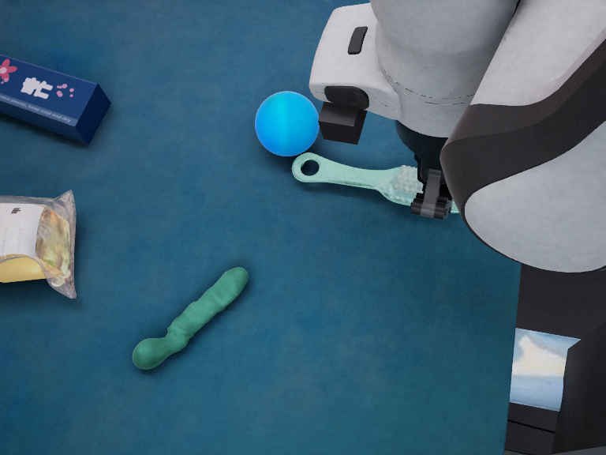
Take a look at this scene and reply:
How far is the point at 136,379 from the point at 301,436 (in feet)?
0.514

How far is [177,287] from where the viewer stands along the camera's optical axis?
609 millimetres

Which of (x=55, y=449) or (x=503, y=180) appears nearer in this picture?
(x=503, y=180)

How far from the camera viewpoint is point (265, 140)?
610 mm

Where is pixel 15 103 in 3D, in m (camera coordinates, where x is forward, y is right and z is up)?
(0.662, -0.295, 0.127)

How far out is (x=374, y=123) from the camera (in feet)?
2.129

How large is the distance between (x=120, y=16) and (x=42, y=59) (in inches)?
3.92

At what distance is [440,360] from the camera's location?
558 mm

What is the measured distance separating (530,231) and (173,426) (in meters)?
0.401

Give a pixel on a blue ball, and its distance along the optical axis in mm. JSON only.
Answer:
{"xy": [293, 118], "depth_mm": 595}

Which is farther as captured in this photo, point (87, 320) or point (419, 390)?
point (87, 320)

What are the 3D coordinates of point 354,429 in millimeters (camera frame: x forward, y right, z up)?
(545, 44, -170)

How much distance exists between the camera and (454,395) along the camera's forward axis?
0.546m

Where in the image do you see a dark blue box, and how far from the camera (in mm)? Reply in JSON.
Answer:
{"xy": [52, 99], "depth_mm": 659}

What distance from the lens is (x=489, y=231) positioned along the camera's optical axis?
280 mm

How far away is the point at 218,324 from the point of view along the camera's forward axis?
1.940 ft

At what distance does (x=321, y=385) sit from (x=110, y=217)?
0.267m

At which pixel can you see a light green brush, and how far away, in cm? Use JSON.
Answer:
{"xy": [398, 178], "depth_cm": 58.8}

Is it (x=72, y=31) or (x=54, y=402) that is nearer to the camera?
(x=54, y=402)

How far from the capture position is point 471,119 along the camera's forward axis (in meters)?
0.272
